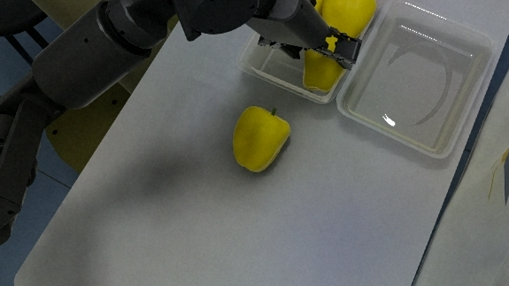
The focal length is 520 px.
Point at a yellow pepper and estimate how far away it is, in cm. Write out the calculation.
Position in the image: (252, 135)
Endpoints: (240, 164), (275, 108)
Apparent span = sqrt((275 - 240)**2 + (164 - 108)**2) = 66 px
Actual span ~ 9.3 cm
Depth = focal length * actual span / apparent span = 520 * 9.3 / 66 = 73.3 cm
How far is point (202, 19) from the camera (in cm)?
41.6
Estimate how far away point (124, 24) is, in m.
0.44
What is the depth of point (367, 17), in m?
0.77
